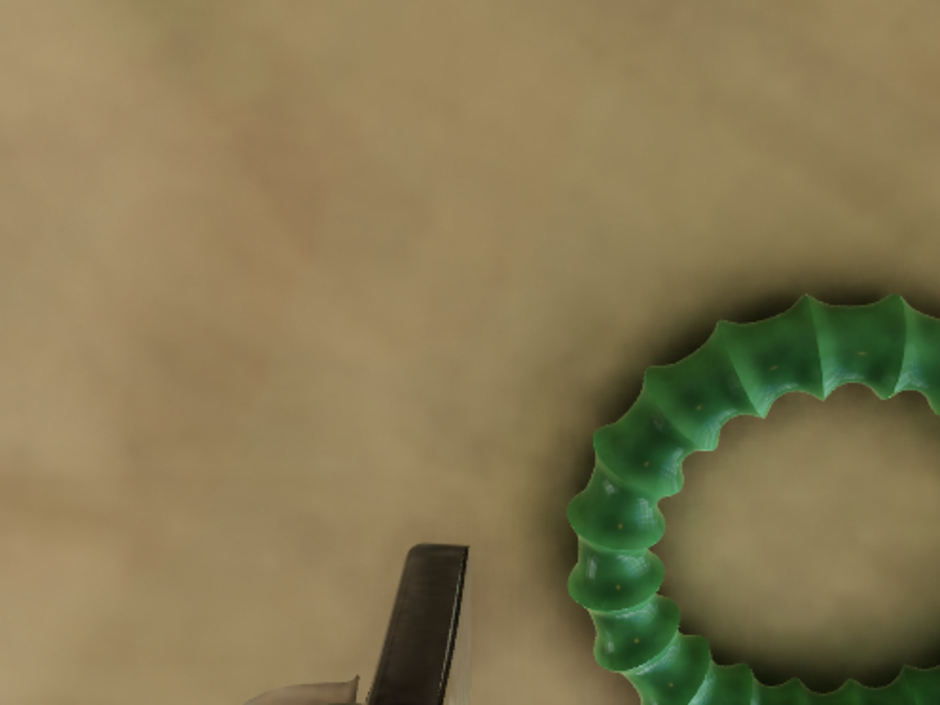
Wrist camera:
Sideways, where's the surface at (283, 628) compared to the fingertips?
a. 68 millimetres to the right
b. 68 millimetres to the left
b.
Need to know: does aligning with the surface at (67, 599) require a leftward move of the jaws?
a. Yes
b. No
a.
